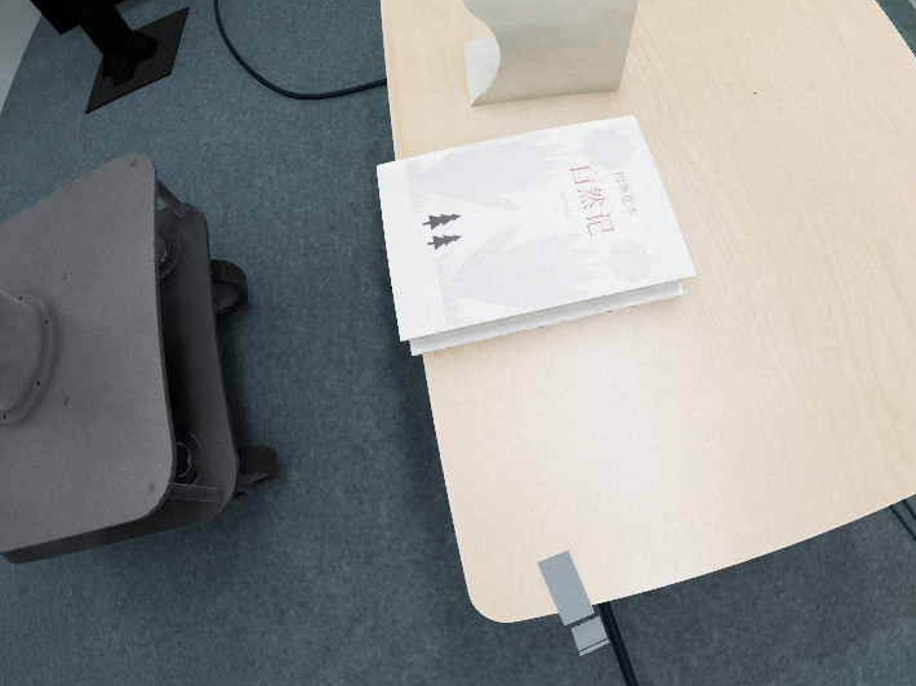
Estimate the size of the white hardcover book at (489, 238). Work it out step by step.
True size ≈ 20.9 cm
Edges: (388, 261), (668, 199)
Size in the image = √((668 - 388)² + (261 - 199)²) = 287 px
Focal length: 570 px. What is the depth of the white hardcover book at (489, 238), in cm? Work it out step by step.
Depth = focal length × true size / size in the image = 570 × 20.9 / 287 = 41.5 cm
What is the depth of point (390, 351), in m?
1.026
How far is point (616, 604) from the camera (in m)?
0.888
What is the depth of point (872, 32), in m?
0.535
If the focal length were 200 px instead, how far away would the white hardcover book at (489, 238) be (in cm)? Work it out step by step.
Depth = focal length × true size / size in the image = 200 × 20.9 / 287 = 14.6 cm
